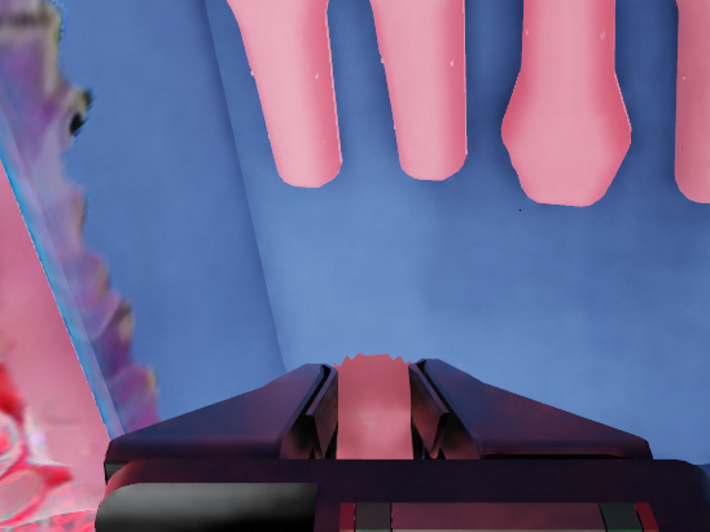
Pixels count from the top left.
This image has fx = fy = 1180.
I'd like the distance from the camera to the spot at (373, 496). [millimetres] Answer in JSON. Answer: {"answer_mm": 129}
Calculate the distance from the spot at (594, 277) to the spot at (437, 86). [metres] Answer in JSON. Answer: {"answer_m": 0.072}
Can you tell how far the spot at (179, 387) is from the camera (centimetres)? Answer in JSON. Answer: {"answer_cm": 30.9}
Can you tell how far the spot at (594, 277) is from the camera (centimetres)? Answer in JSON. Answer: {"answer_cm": 29.8}
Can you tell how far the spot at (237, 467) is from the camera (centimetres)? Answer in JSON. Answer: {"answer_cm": 13.4}
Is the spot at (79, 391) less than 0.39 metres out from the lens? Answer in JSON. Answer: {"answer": true}
